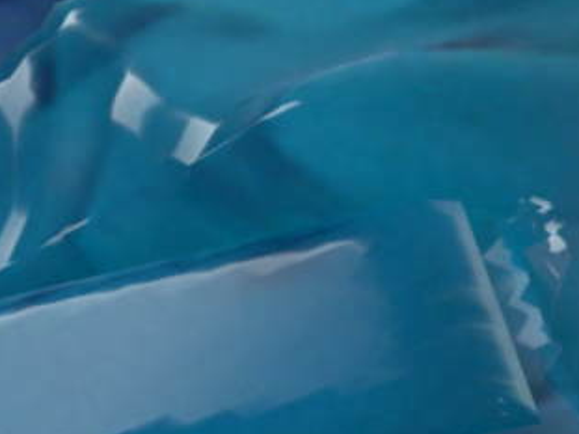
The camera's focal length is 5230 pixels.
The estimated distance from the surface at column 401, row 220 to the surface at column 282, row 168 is 15 mm.
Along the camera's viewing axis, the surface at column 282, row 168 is 531 mm out.
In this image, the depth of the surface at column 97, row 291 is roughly 526 mm.
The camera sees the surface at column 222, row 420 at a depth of 504 mm.
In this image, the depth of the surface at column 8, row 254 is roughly 541 mm.
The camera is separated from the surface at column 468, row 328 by 507 mm.
